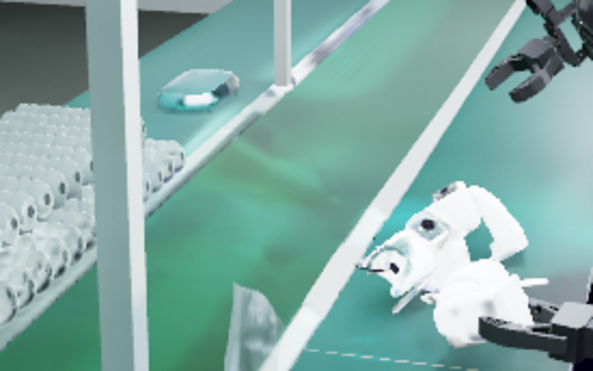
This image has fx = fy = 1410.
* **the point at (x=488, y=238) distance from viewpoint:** 2.56 metres.
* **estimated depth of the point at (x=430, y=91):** 3.53 metres.
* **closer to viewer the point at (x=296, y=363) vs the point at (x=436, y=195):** The point at (x=296, y=363).
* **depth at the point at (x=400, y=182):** 2.85 metres.
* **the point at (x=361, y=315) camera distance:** 2.24 metres.
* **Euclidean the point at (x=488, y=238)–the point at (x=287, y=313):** 0.49 metres.
